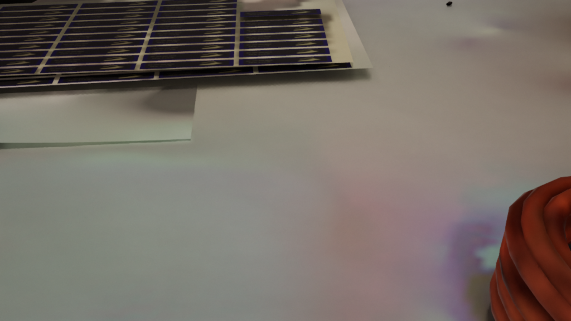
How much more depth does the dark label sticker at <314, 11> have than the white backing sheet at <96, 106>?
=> 3.7 inches
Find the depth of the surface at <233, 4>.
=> 21.1 inches
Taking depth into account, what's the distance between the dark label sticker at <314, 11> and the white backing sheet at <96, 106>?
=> 6.5 inches
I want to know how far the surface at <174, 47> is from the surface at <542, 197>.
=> 10.7 inches
